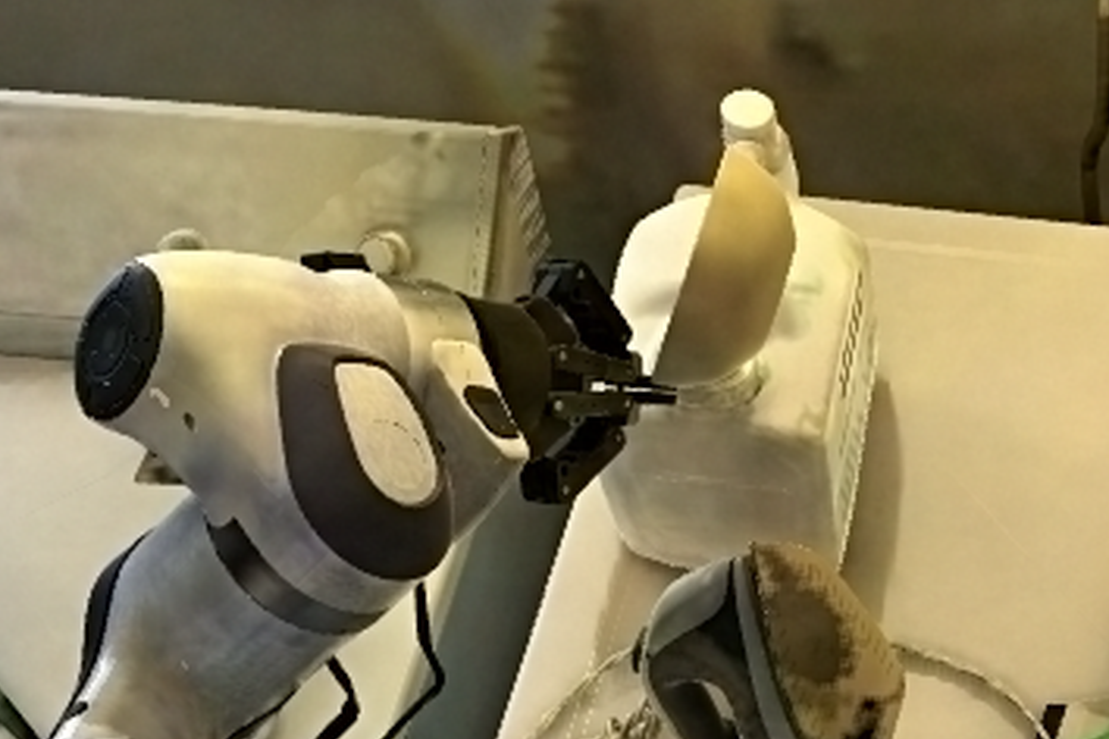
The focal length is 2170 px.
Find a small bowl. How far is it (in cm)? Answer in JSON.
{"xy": [725, 248], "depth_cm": 112.4}
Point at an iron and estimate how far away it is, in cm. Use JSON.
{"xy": [791, 690], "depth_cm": 121.2}
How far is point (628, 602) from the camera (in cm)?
148.6
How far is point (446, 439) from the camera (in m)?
0.995
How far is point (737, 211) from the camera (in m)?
1.132
